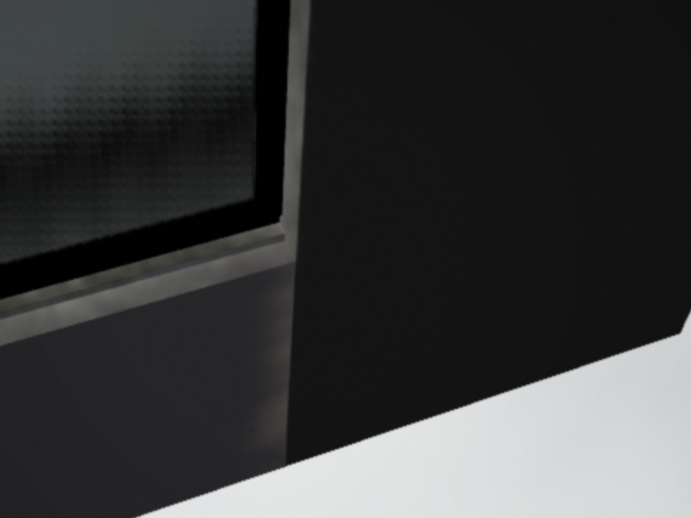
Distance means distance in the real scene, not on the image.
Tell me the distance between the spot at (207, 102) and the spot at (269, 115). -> 0.12 m
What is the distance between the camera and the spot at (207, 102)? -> 1.86 m
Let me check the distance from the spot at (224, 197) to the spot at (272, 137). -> 0.15 m
